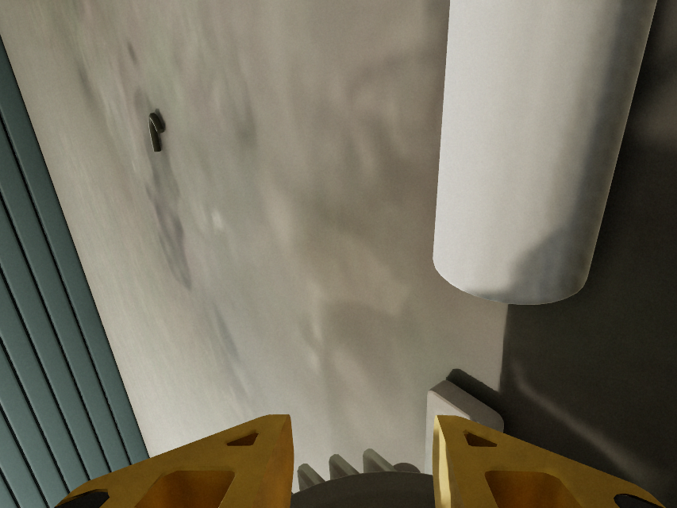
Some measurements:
Prompt: Which object, the white cylinder seen at (537, 147) or the point at (306, 296), has more distance to the camera?
A: the white cylinder seen at (537, 147)
B: the point at (306, 296)
Response: B: the point at (306, 296)

Prompt: the camera and the point at (86, 64) less than 40 centimetres apart?
A: No
B: Yes
Response: A: No

Prompt: distance from camera to the point at (331, 26)?
A: 19.5 centimetres
B: 39.7 centimetres
Response: A: 19.5 centimetres

